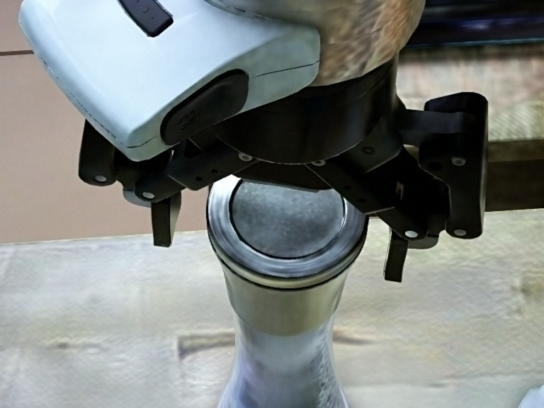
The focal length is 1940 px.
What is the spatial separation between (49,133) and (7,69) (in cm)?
9.9

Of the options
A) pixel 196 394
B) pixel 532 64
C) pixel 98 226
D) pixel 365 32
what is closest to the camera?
pixel 365 32

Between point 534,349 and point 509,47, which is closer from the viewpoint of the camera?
point 534,349

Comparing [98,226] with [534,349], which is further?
[98,226]

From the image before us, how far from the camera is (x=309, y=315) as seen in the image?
77.7cm

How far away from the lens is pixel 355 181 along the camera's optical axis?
698mm

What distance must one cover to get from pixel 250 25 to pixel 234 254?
181 millimetres

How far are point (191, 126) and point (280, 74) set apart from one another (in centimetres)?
3.2

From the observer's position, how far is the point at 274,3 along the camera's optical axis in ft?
1.872

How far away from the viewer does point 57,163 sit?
6.768ft

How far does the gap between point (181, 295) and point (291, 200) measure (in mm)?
204

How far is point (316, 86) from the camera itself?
0.618 m

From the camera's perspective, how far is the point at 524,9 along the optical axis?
106.3 cm

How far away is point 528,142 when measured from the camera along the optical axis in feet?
3.468

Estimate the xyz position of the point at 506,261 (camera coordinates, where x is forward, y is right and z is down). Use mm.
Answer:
(960, 116, 29)

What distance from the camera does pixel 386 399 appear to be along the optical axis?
91.9cm

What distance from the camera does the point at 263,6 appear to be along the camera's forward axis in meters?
0.573

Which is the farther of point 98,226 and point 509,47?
point 98,226

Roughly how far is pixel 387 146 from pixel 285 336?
0.442 feet

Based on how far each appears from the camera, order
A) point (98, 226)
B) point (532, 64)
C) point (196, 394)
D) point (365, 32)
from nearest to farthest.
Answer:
point (365, 32), point (196, 394), point (532, 64), point (98, 226)

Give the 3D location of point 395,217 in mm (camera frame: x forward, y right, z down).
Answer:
(720, 46, 5)

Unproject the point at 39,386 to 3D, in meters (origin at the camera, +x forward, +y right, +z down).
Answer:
(0.922, -0.111, 0.087)

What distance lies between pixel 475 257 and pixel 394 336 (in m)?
0.061
